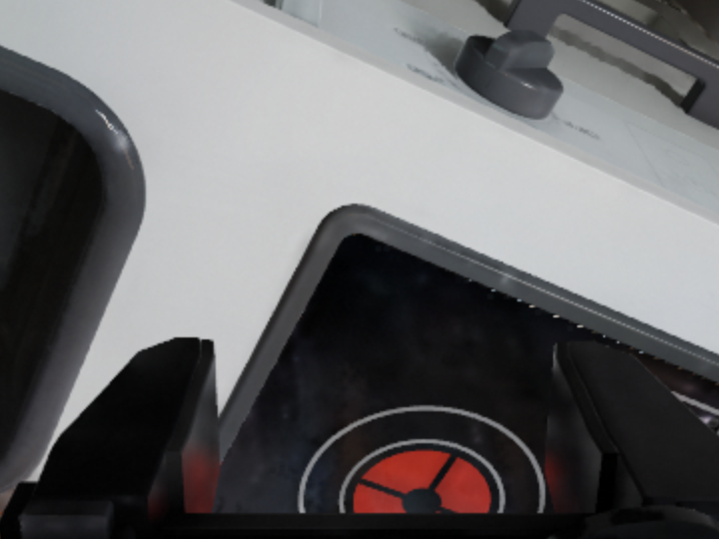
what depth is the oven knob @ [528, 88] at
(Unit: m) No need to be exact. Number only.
0.34
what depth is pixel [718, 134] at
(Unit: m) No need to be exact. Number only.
0.47
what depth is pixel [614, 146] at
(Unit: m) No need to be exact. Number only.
0.37
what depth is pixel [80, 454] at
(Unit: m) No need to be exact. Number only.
0.12
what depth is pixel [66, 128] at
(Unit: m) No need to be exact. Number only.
0.36
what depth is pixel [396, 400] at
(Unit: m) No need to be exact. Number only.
0.34
